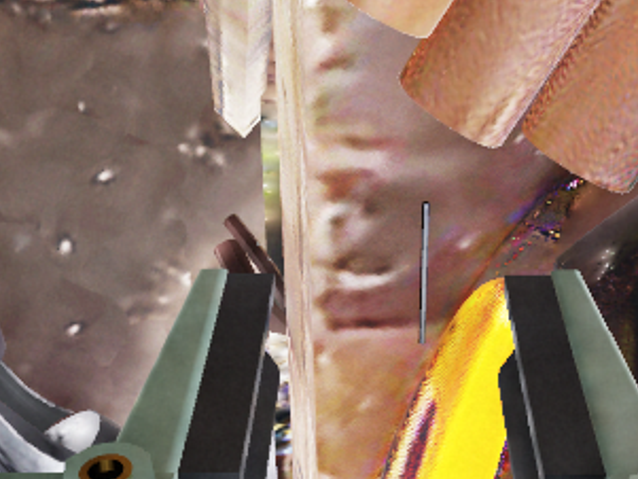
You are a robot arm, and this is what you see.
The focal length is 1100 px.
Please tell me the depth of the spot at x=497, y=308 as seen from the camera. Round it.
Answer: 0.24m.
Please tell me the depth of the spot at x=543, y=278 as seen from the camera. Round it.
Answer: 0.17m.
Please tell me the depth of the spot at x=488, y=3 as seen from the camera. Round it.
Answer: 0.20m.
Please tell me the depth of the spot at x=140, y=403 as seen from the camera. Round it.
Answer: 0.15m.
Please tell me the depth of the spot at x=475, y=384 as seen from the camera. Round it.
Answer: 0.23m.
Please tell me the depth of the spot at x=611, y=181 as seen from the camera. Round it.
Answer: 0.21m.
